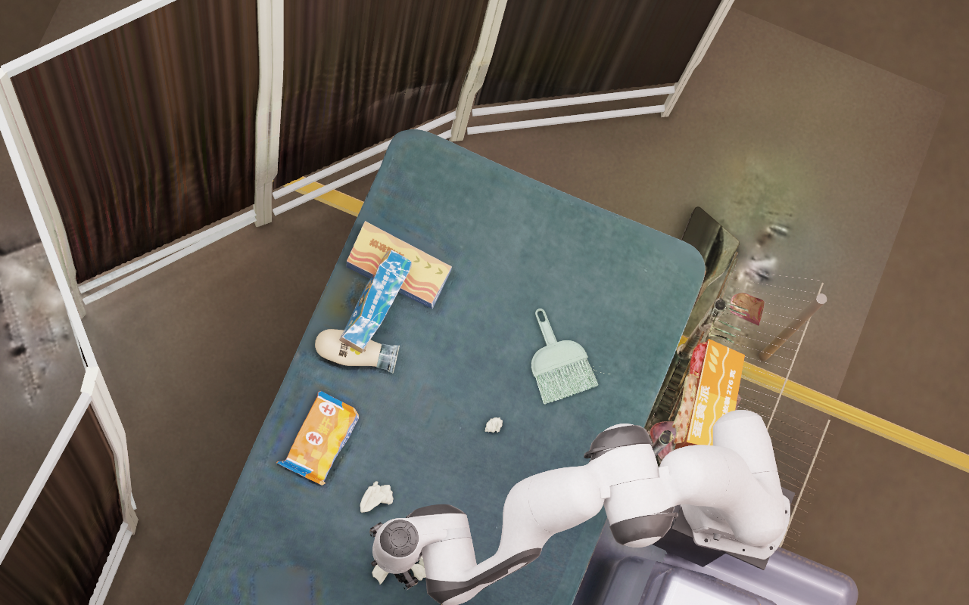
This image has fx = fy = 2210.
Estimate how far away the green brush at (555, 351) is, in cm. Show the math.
True size ≈ 10.4 cm
Opposite edges: (531, 361), (578, 343)
Size in the image = √((578 - 531)² + (361 - 343)²) = 50 px
Distance from the camera = focal length · true size / size in the image = 2210 · 10.4 / 50 = 459.7 cm
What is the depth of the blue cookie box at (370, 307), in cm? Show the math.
True size ≈ 21.1 cm
Opposite edges: (350, 346), (400, 254)
Size in the image = √((400 - 350)² + (346 - 254)²) = 105 px
Distance from the camera = focal length · true size / size in the image = 2210 · 21.1 / 105 = 444.1 cm
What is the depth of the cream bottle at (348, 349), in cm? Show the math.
True size ≈ 13.0 cm
Opposite edges: (316, 338), (377, 359)
Size in the image = √((377 - 316)² + (359 - 338)²) = 65 px
Distance from the camera = focal length · true size / size in the image = 2210 · 13.0 / 65 = 442.0 cm
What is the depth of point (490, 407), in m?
4.475
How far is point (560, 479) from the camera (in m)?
3.868
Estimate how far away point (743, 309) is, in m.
4.714
